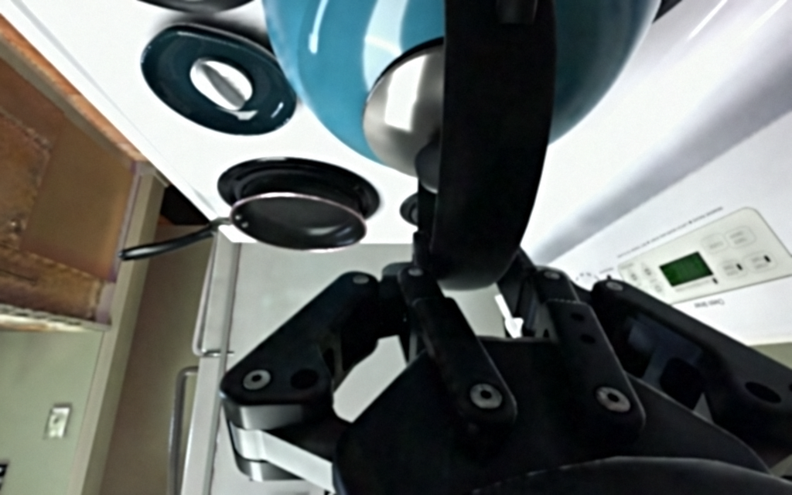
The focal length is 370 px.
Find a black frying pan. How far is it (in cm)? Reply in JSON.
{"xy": [293, 207], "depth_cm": 58.0}
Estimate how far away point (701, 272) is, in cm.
30.7
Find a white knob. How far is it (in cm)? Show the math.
Location: (228, 76)
Endpoints: (209, 98), (233, 63)
Size in the image = √((233 − 209)² + (98 − 63)²) = 42 px
True size ≈ 3.7 cm
Distance from the camera = focal length × true size / size in the image = 370 × 3.7 / 42 = 32.6 cm
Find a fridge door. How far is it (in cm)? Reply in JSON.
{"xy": [220, 274], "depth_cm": 93.9}
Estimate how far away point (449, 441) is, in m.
0.07
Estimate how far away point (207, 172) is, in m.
0.50
